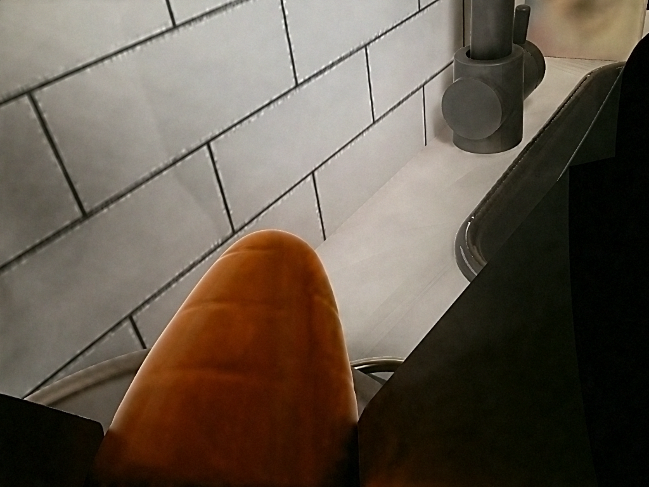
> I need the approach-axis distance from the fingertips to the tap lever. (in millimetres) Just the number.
265
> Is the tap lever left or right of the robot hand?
right
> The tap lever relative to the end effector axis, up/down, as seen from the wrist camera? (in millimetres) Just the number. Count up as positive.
55
